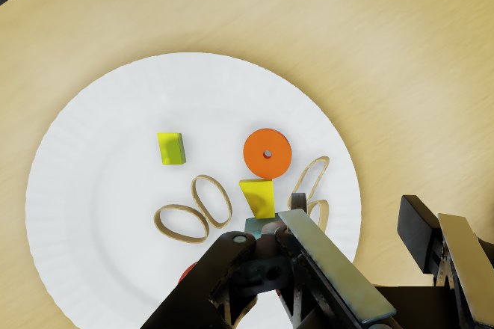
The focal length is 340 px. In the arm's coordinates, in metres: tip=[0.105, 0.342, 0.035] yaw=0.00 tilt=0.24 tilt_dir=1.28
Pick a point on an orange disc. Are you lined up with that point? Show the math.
Orange disc: at (253, 156)
Spot straight below the gripper: (324, 188)
Offset right in the picture ≈ -0.051 m
Offset up in the picture ≈ 0.024 m
Picture right, in the arm's axes = (cos(yaw), sin(yaw)) = (cos(0.00), sin(0.00)) = (1.000, 0.000)
Picture up, in the arm's axes = (-sin(yaw), cos(yaw)) = (0.000, 1.000)
Move = offset right × picture right + offset up × picture up = -0.051 × (1.000, 0.000) + 0.024 × (0.000, 1.000) = (-0.051, 0.024) m
Goal = tip + move = (0.105, 0.342) + (-0.051, 0.024) = (0.054, 0.366) m
Length of the move = √((-0.051)² + 0.024²) = 0.056 m
Lined up (within 0.02 m)? 0.056 ≥ 0.02, so no
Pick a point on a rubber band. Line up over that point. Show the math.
Rubber band: at (196, 197)
Spot straight below the gripper: (324, 188)
Offset right in the picture ≈ -0.092 m
Offset up in the picture ≈ -0.006 m
Picture right, in the arm's axes = (cos(yaw), sin(yaw)) = (cos(0.00), sin(0.00)) = (1.000, 0.000)
Picture up, in the arm's axes = (-sin(yaw), cos(yaw)) = (0.000, 1.000)
Move = offset right × picture right + offset up × picture up = -0.092 × (1.000, 0.000) + (-0.006) × (0.000, 1.000) = (-0.092, -0.006) m
Goal = tip + move = (0.105, 0.342) + (-0.092, -0.006) = (0.013, 0.336) m
Length of the move = √((-0.092)² + (-0.006)²) = 0.092 m
Lined up before the move (within 0.02 m)? 0.092 ≥ 0.02, so no
